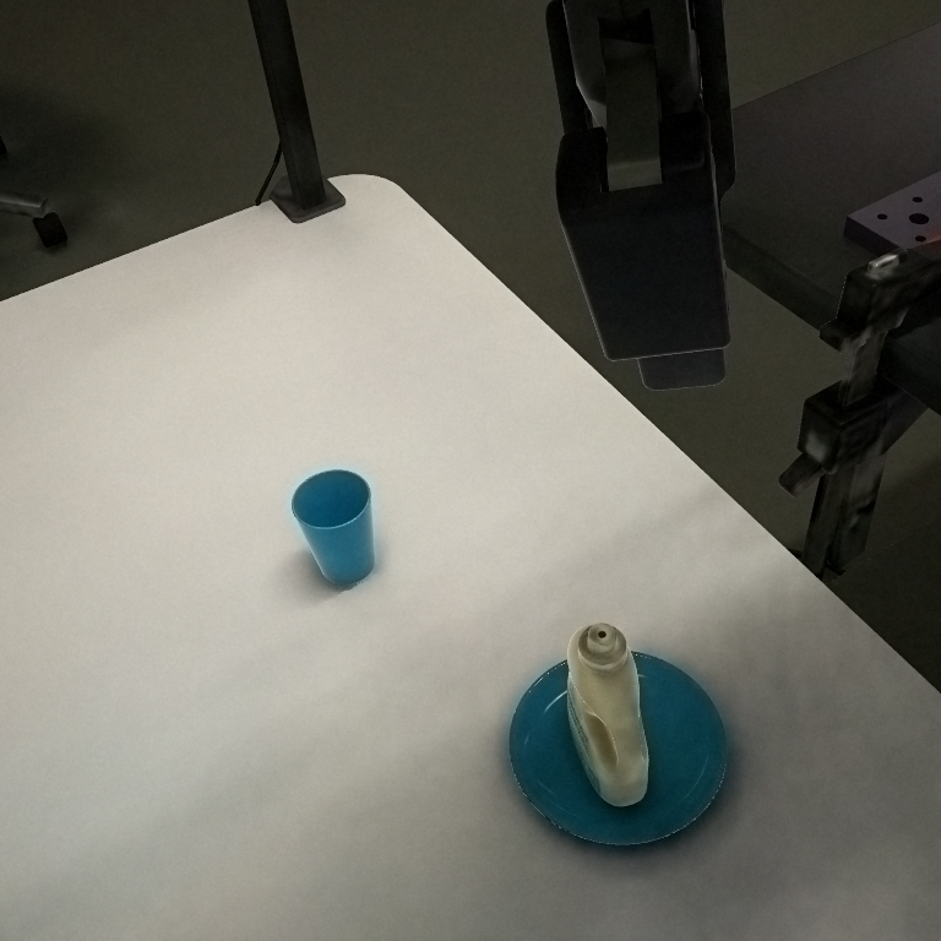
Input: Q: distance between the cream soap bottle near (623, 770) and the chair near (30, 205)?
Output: I get 1863 mm.
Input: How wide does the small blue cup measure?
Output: I'd put it at 37 mm.
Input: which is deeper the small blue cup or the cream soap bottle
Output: The small blue cup is further away.
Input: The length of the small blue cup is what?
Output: It comes to about 62 mm.
